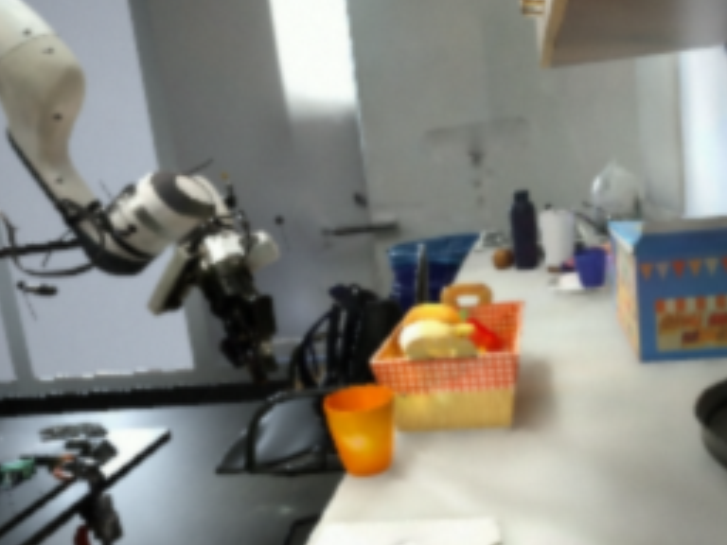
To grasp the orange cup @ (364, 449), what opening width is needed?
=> That'd be about 6.5 cm.
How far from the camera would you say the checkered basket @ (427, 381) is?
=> About 75.1 cm.
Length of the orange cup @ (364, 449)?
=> 10.1 cm end to end.
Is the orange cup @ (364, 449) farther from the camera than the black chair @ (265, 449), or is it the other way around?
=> The black chair is further away.
